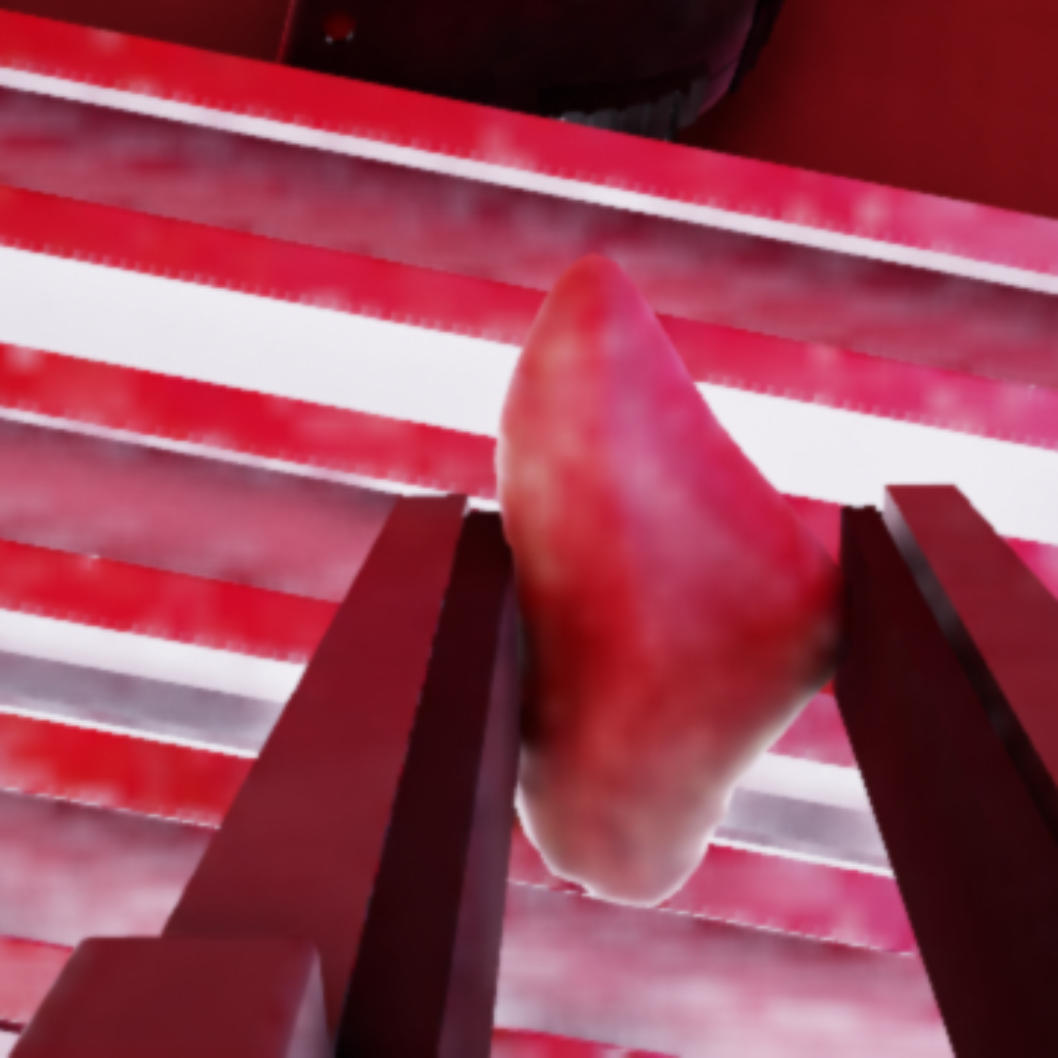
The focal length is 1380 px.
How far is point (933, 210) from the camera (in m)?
0.139
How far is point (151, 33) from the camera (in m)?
0.188
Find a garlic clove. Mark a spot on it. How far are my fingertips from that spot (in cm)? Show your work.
Where the fingertips would meet: pixel (675, 599), depth ~ 8.3 cm
Garlic clove: pixel (650, 559), depth ~ 7.1 cm
Ahead = object depth - fingertip depth = 7.1 - 8.3 = -1.2 cm
Right of the fingertips ~ -0.2 cm
Down from the fingertips ~ -0.3 cm
Straight-line distance = sqrt(ahead**2 + right**2 + down**2) = sqrt((-1.2)**2 + (-0.2)**2 + (-0.3)**2) = 1.3 cm
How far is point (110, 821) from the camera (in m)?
0.132
